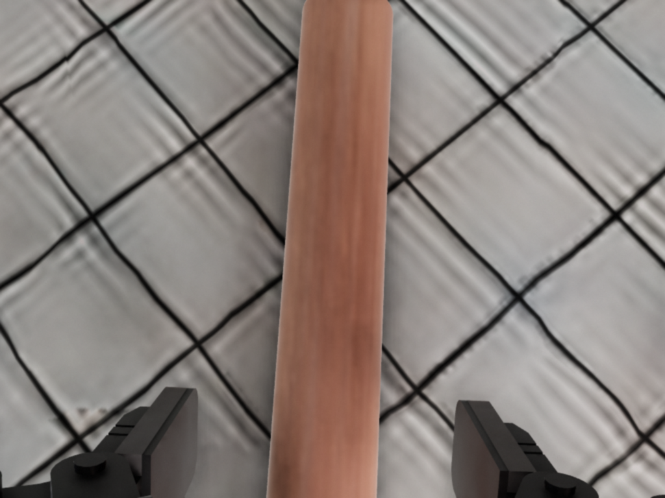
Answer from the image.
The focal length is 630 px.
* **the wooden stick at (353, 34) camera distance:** 166 millimeters
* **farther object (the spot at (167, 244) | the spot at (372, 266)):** the spot at (167, 244)
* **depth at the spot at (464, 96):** 191 millimeters
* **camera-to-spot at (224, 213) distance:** 181 millimeters
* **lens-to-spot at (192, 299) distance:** 176 millimeters
